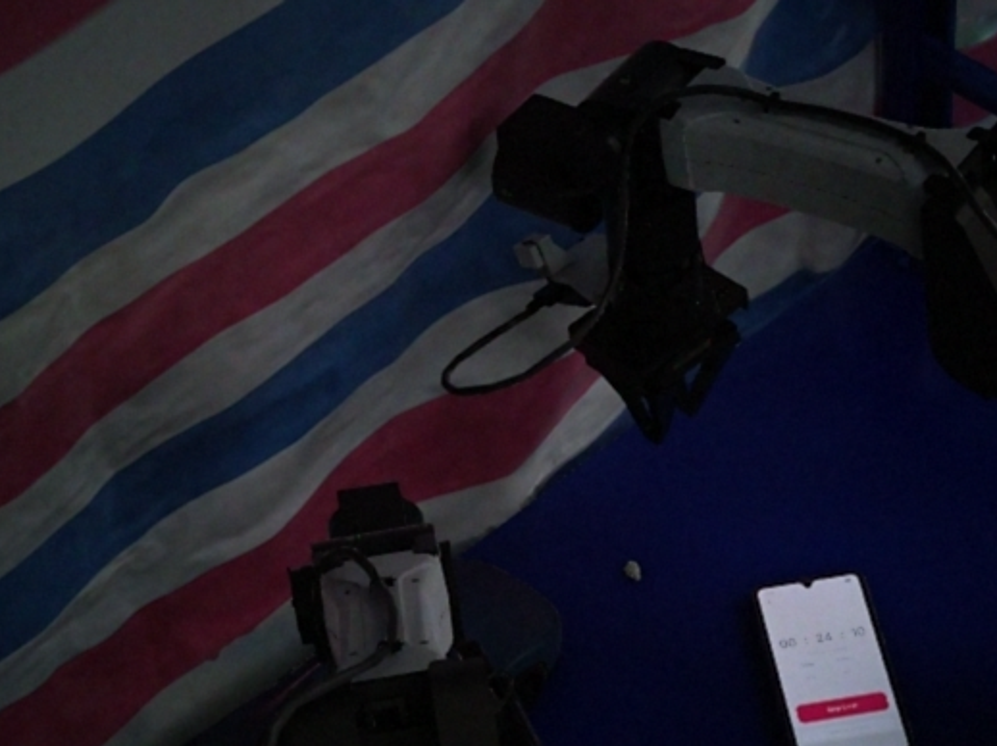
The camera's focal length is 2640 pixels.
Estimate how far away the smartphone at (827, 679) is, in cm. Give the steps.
Actual span ≈ 7.9 cm
Edge pixels: (773, 694), (890, 663)
Apparent span = √((890 - 773)² + (694 - 663)²) = 121 px
Distance = focal length · actual span / apparent span = 2640 · 7.9 / 121 = 172.4 cm
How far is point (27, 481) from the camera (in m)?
1.48
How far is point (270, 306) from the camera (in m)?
1.57
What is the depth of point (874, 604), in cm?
176.3
